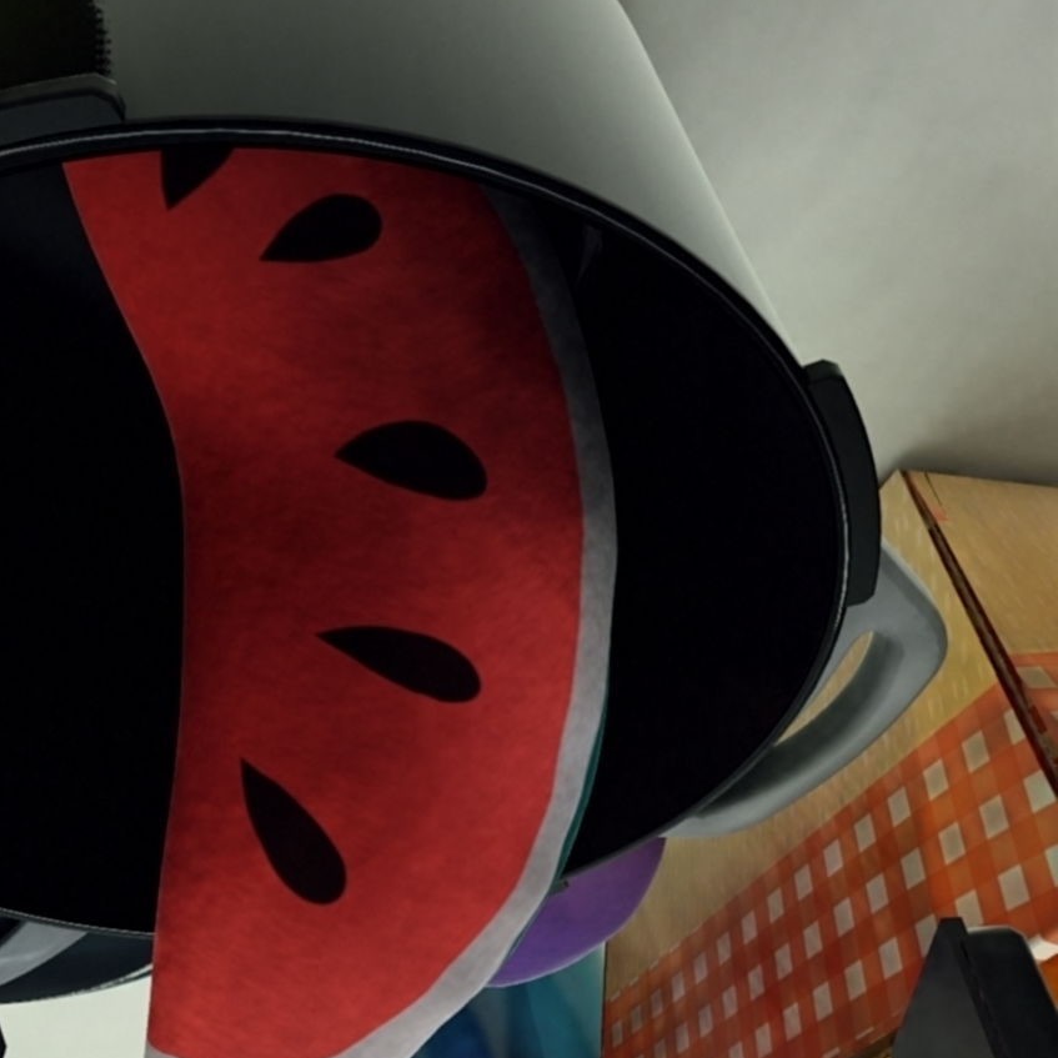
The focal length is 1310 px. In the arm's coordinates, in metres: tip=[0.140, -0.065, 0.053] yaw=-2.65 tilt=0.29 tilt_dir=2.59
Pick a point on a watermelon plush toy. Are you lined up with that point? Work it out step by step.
Watermelon plush toy: at (352, 710)
Going straight down, the gripper lands at: (353, 342)
Error right in the picture ≈ -0.006 m
Error up in the picture ≈ 0.011 m (as if seen from straight overhead; perspective puts the point's pixel below the landing spot)
Picture right, in the arm's axes = (cos(yaw), sin(yaw)) = (cos(-2.65), sin(-2.65)) = (-0.882, -0.472)
Picture up, in the arm's axes = (-sin(yaw), cos(yaw)) = (0.472, -0.882)
Move = error right · picture right + error up · picture up = -0.006 · (-0.882, -0.472) + 0.011 · (0.472, -0.882) = (0.010, -0.007) m
Target = tip + move = (0.140, -0.065) + (0.010, -0.007) = (0.150, -0.072) m
Distance to move = √(0.010² + (-0.007)²) = 0.012 m
Lined up (within 0.02 m)? 0.012 < 0.02, so yes
